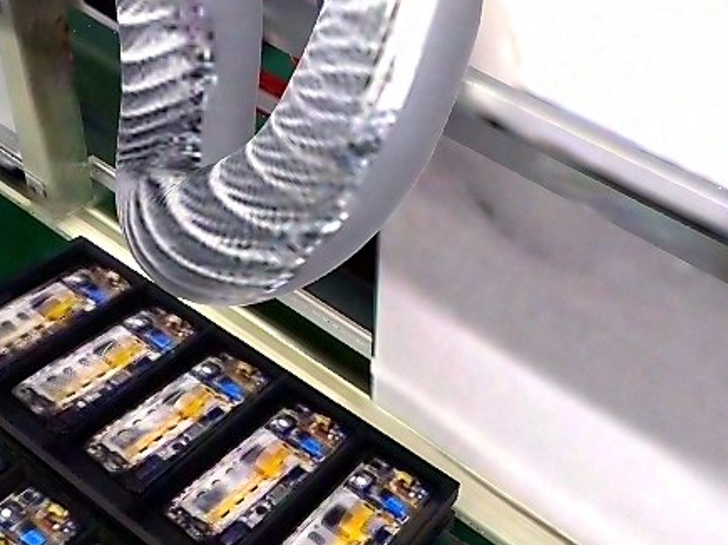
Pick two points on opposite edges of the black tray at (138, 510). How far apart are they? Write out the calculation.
Physical span ≈ 19.9 cm
Opposite edges: (107, 511), (243, 341)
Apparent span = √((243 - 107)² + (511 - 341)²) = 218 px
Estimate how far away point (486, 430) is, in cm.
75.5
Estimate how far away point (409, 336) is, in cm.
74.9
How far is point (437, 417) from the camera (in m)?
0.791
